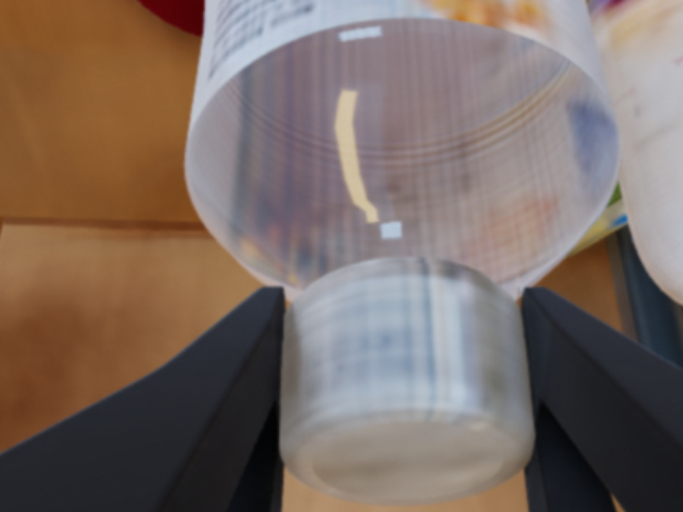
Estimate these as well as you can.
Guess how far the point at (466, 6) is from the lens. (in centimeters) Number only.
11
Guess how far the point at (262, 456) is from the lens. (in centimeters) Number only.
10
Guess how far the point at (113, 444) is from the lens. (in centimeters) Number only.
6
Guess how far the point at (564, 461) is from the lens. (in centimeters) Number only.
10
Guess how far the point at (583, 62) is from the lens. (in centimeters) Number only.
12
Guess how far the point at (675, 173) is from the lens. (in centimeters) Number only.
27
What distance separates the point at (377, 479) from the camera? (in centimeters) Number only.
11
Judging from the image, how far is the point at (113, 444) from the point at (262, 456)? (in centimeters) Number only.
4
